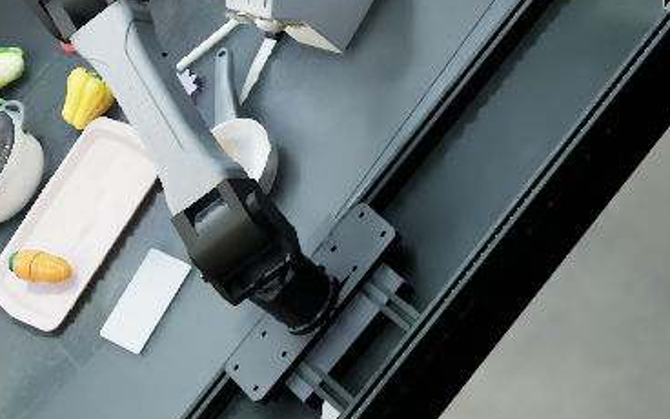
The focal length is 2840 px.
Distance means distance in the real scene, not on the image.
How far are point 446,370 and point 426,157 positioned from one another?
8.72 inches

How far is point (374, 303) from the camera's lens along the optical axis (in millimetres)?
2534

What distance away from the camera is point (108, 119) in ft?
9.62

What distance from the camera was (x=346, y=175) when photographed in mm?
2672

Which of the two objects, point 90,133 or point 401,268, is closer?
point 401,268

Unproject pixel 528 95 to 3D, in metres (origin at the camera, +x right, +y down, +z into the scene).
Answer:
(0.174, -0.102, 2.570)

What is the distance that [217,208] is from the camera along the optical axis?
2.50 m

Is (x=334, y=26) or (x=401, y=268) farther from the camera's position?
(x=334, y=26)

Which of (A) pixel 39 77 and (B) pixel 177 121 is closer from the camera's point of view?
(B) pixel 177 121

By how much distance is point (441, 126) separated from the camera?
2.61m

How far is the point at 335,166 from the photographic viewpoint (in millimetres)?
2688

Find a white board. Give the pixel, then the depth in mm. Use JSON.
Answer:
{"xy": [164, 286], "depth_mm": 2753}

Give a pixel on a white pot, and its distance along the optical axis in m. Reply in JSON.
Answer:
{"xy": [24, 161], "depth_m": 2.947}

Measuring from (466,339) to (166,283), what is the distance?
38.1cm

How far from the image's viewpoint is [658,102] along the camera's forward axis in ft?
8.19

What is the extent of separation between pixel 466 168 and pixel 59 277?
48.8 cm

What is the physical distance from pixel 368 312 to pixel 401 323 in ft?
0.15

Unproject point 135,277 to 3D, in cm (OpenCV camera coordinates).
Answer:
(-19.6, 6.7, 278.8)

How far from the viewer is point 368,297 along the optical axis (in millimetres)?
2542
